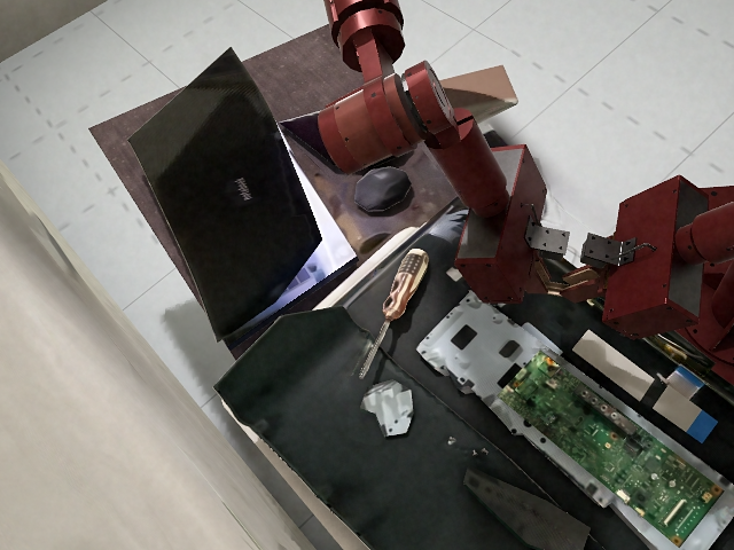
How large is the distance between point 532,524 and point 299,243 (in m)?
0.487

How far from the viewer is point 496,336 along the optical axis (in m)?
0.843

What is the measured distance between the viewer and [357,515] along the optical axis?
2.521ft

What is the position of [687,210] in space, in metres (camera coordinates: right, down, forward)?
(0.300, -0.061, 0.645)

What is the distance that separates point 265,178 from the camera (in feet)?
3.449

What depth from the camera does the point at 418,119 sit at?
0.555m

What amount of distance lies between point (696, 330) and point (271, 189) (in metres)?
0.894

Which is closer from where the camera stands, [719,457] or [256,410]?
[719,457]

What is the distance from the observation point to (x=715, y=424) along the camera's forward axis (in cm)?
75.8

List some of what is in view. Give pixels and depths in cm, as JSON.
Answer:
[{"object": "dark grey bracket", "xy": [535, 515], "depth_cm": 72.7}, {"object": "laptop", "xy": [271, 232], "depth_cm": 102.0}, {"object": "dark grey computer mouse", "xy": [379, 181], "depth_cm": 118.1}, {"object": "silvery metal plate", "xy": [481, 343], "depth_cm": 84.1}, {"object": "green circuit board", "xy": [543, 402], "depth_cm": 79.0}, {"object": "screwdriver", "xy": [399, 289], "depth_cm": 87.8}]

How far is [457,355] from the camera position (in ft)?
2.751

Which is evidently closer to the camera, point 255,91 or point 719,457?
point 719,457

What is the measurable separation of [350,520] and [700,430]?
1.305ft

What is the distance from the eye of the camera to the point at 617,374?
80.4 cm

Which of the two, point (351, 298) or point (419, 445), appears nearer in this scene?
point (419, 445)

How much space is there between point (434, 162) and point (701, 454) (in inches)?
26.07

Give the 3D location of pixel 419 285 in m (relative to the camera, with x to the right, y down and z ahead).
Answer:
(0.069, 0.014, 0.910)

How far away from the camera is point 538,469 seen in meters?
0.768
